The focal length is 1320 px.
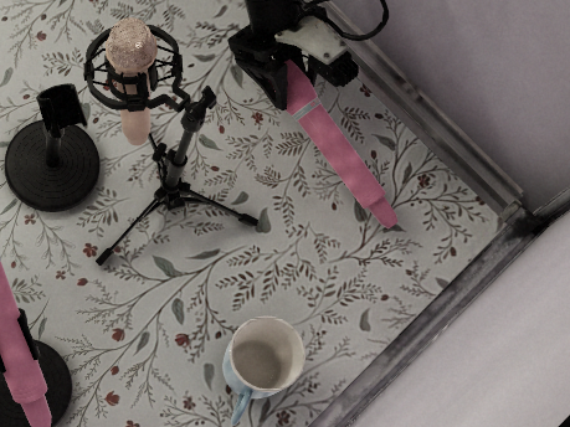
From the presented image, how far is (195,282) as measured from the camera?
60.99 inches

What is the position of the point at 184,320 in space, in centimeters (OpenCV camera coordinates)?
(-11.7, 12.5, 153.4)

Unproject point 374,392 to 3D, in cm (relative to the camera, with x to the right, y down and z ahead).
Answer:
(10.5, 21.2, 157.5)

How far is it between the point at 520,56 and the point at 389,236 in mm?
269

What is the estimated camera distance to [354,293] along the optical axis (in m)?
1.581

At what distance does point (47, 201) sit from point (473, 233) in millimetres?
515

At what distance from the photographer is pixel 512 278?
147.0cm

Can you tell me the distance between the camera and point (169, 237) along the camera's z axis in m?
1.558

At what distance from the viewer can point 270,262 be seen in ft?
5.158

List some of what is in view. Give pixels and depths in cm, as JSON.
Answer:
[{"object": "short black stand", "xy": [47, 181], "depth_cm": 153.0}, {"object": "black tripod stand", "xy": [170, 180], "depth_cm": 147.2}, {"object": "light blue mug", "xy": [266, 353], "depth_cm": 153.3}]

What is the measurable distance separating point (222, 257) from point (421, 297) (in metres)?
0.242

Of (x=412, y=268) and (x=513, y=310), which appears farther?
(x=412, y=268)

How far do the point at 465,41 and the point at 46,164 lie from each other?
1.650ft

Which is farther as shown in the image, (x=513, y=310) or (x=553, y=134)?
(x=553, y=134)

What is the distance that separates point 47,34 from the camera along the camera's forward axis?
1.600m

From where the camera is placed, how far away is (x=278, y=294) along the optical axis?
1563mm

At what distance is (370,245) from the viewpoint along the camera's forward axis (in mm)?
1601

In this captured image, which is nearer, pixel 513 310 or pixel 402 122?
pixel 513 310
